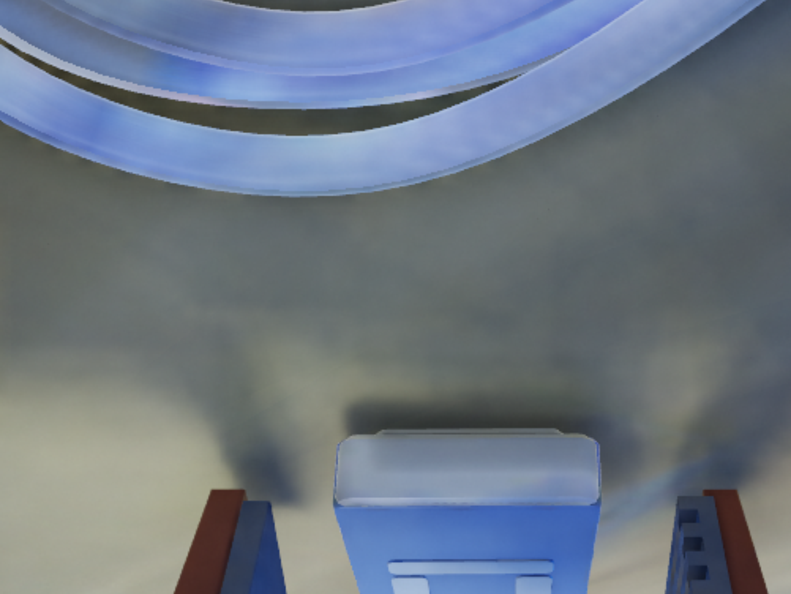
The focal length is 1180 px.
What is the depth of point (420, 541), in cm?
12.8
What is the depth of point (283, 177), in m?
0.08
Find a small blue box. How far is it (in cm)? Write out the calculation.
Position in the image: (510, 498)
Endpoints: (339, 528), (598, 528)
Apparent size = 598 − 339 = 259 px
Physical size ≈ 2.8 cm
Distance from the camera = focal length × physical size / apparent size = 1180 × 2.8 / 259 = 12.8 cm
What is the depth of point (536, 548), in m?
0.13
